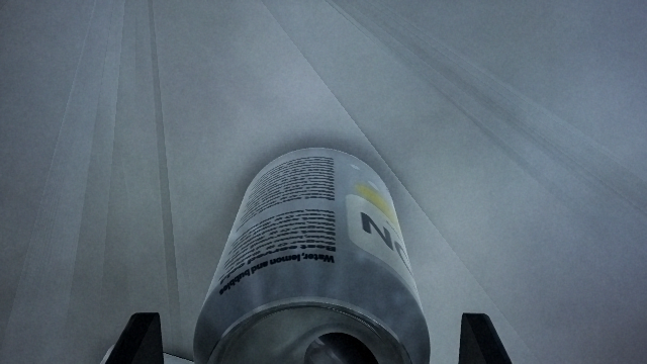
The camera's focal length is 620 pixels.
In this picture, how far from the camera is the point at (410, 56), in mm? 248 millimeters.
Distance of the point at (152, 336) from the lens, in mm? 165 millimeters.
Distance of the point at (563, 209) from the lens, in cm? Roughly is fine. 27 centimeters.
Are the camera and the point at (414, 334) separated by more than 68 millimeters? Yep.
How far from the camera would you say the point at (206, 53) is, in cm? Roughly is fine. 25 centimeters.
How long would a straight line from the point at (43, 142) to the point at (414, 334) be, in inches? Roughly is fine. 7 inches.
